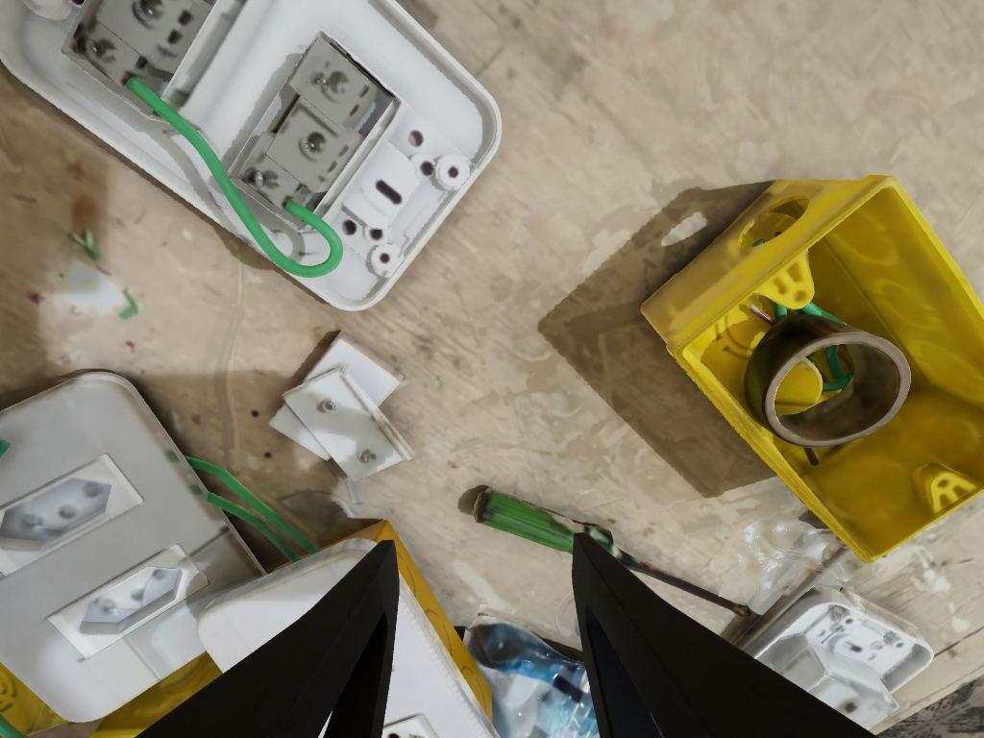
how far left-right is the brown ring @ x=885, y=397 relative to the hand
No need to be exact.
right 0.13 m
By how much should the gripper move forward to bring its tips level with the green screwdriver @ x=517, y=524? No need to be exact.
0.07 m
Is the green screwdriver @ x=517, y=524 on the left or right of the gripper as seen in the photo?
right
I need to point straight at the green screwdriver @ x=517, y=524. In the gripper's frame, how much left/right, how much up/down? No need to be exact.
right 0.01 m; down 0.05 m
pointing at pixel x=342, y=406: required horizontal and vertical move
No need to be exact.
left 0.05 m; up 0.00 m
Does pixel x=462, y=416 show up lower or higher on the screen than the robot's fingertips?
higher
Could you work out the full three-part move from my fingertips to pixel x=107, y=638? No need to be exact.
left 0.15 m; down 0.08 m; forward 0.05 m
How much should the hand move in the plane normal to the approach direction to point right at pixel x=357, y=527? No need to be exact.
left 0.05 m; down 0.06 m
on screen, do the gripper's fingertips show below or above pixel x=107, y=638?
above
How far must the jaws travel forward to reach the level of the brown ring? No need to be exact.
0.05 m
